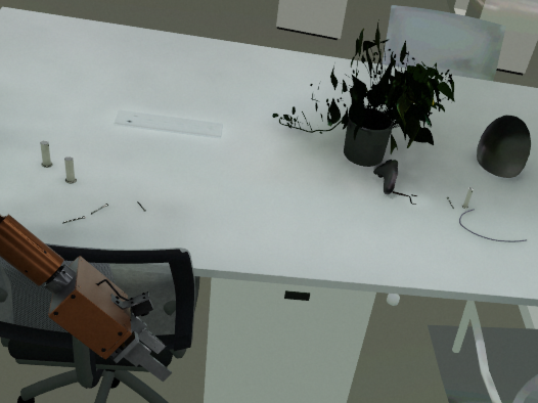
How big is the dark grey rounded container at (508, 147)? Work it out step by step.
Real size ≈ 18.6 cm
Opposite edges: (493, 174), (516, 116)
Apparent size = √((516 - 493)² + (174 - 116)²) = 62 px
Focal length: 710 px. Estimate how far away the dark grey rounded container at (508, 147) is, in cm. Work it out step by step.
Distance from the camera = focal length · real size / apparent size = 710 · 18.6 / 62 = 213.0 cm
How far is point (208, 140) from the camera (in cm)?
201.8
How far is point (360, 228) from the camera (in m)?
1.856
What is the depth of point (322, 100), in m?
2.325
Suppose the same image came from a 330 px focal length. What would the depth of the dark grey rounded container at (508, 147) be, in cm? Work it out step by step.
Distance from the camera = focal length · real size / apparent size = 330 · 18.6 / 62 = 99.0 cm
